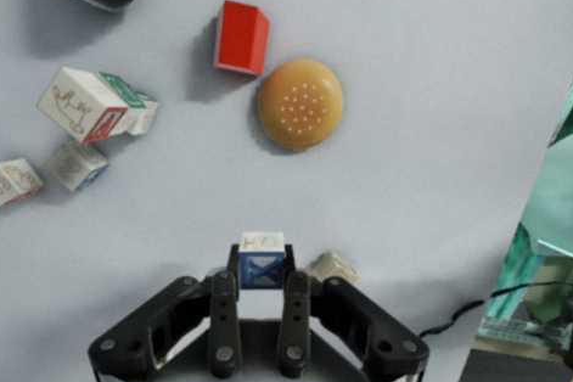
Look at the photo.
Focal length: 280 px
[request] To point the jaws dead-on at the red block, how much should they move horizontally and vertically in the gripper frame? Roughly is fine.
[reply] 1 cm left, 15 cm up
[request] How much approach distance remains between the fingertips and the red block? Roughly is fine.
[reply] Approximately 6 cm
